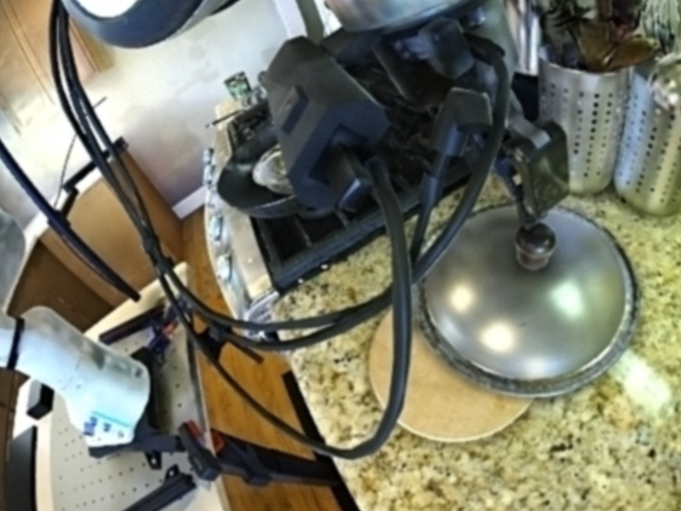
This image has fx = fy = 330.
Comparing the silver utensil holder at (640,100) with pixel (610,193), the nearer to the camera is the silver utensil holder at (640,100).
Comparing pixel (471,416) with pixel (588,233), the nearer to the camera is pixel (471,416).
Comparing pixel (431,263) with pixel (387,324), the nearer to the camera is pixel (431,263).
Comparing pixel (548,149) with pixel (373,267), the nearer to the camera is pixel (548,149).
